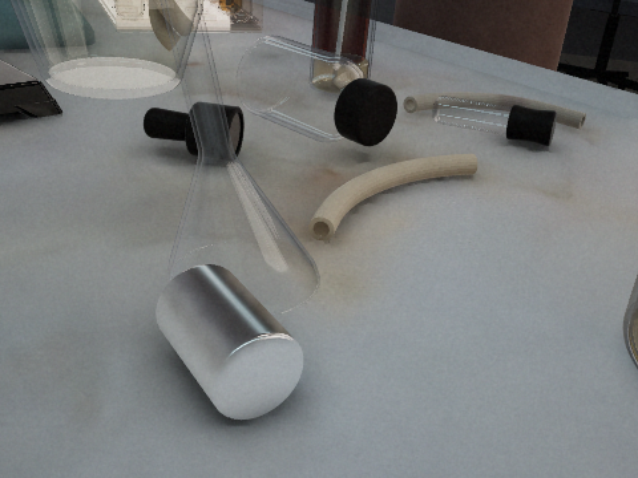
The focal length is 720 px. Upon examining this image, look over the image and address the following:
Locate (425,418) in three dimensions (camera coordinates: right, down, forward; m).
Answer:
(0.021, 0.036, 0.141)

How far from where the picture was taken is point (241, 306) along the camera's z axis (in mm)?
137

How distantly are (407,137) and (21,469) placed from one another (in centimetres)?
20.7

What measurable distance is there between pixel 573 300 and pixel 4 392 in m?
0.136

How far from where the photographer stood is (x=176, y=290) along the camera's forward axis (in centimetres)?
14.4

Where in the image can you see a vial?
(449, 113)

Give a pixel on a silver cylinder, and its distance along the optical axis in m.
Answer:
(266,373), 0.133 m

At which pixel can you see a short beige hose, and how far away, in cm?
[319, 231], 20.7 cm

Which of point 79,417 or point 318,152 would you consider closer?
point 79,417

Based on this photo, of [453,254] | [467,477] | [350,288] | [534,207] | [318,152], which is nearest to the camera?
[467,477]

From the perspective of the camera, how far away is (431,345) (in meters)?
0.163

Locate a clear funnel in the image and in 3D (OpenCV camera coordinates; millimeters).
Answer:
(243,223), at (-17, -3, 159)

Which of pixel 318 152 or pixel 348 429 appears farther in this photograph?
pixel 318 152

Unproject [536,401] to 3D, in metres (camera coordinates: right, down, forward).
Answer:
(0.045, 0.034, 0.148)

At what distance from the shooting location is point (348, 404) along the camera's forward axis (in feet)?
0.469

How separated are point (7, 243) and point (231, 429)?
0.301ft

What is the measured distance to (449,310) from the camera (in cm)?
17.7

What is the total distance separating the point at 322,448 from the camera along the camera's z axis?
0.132 meters

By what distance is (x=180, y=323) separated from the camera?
13.9 centimetres

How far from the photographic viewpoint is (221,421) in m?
0.136

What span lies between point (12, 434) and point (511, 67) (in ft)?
1.302
